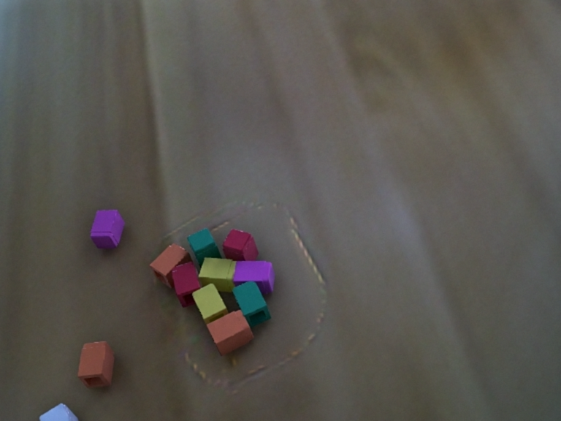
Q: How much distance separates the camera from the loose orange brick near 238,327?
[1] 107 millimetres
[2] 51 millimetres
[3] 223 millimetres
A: [3] 223 millimetres
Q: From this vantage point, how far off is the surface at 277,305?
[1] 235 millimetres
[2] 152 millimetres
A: [1] 235 millimetres
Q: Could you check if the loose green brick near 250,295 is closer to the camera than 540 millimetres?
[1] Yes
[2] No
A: [1] Yes
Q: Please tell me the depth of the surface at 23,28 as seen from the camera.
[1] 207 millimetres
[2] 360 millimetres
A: [2] 360 millimetres
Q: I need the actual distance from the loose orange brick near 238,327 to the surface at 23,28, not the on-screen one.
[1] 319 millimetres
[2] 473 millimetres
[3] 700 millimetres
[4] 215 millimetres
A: [4] 215 millimetres
